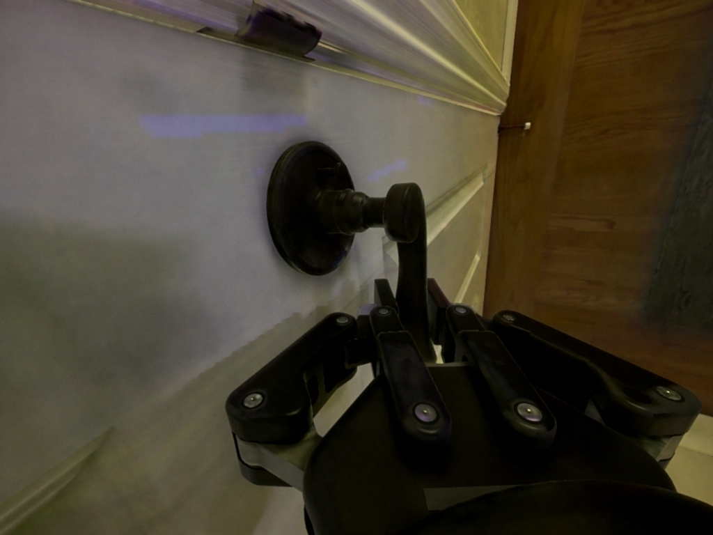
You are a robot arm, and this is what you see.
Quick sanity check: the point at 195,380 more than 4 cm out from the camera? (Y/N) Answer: Y
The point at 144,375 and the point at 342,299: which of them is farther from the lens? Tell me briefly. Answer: Probably the point at 342,299.
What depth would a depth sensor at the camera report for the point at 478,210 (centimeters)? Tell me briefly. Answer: Depth: 62.6 cm.
